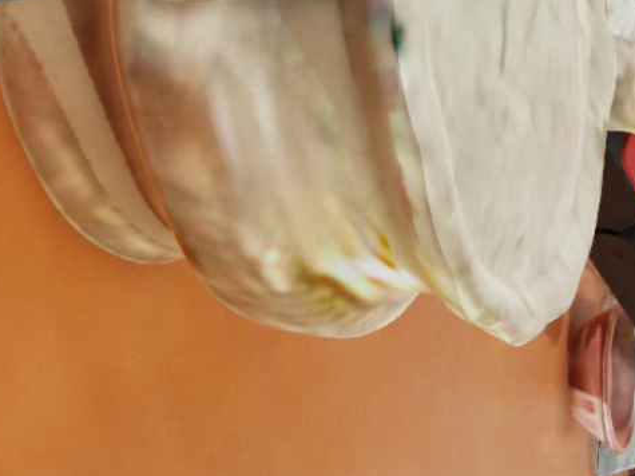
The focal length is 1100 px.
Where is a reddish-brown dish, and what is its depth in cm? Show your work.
Pixel: (604, 344)
Edges: (600, 439), (607, 309)
Size in the image = sqrt((607 - 600)^2 + (439 - 309)^2) = 130 px
Actual size ≈ 8.2 cm
Depth = focal length * actual size / size in the image = 1100 * 8.2 / 130 = 69.4 cm
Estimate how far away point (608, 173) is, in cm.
39.0
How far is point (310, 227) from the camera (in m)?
0.241
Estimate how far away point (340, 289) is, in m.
0.257
